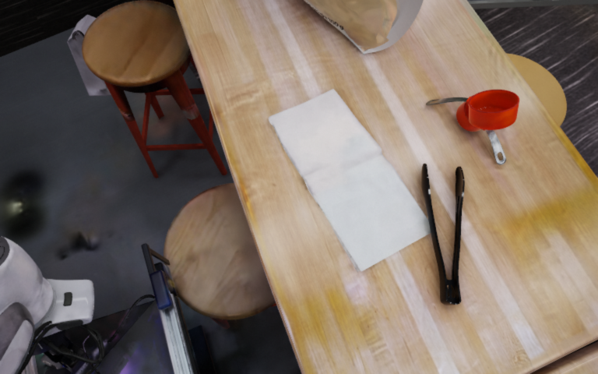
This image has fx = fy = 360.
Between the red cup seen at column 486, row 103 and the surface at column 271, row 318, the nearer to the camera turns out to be the red cup seen at column 486, row 103.
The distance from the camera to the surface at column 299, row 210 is 59.4 cm.
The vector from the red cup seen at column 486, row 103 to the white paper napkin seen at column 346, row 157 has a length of 26.4 cm.
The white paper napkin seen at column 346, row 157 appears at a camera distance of 63.1 cm.
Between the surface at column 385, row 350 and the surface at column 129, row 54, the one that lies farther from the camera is the surface at column 129, row 54.
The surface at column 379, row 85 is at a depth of 69.6 cm.
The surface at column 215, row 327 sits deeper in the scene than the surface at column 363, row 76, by 71.1 cm.
